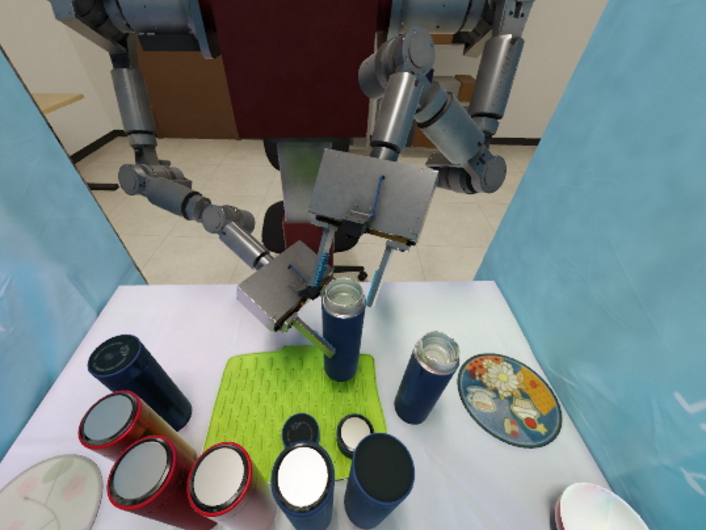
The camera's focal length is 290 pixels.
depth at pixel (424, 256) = 203.6 cm.
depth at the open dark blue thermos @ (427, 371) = 41.0 cm.
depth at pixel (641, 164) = 45.5 cm.
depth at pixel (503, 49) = 50.5 cm.
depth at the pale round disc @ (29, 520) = 38.0 cm.
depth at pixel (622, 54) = 48.9 cm.
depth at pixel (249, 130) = 58.3 cm.
